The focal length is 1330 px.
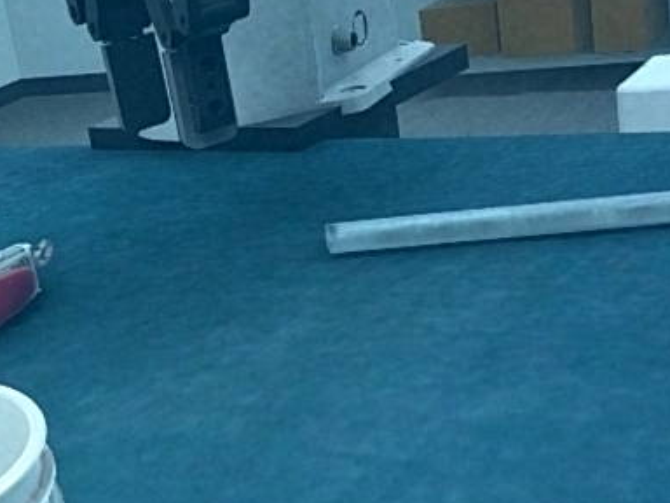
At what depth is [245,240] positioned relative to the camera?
2.101ft

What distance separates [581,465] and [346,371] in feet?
0.356

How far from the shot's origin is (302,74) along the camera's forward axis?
0.813 m

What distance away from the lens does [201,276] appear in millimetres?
598

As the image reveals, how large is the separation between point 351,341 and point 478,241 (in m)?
0.109

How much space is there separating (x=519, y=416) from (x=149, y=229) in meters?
0.303

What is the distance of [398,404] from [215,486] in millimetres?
72

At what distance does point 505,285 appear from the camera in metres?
0.535

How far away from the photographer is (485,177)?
2.231ft

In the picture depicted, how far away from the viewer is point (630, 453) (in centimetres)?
39.6

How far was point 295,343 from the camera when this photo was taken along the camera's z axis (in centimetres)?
50.8

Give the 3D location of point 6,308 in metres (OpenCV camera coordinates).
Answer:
(-0.142, 0.024, 0.565)

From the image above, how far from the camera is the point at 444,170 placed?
703mm

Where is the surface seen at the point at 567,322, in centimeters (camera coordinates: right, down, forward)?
(8.1, 2.5, 49.3)

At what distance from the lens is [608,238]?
22.45 inches

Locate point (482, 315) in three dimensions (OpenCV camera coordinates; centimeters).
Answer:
(5.4, 2.4, 51.0)
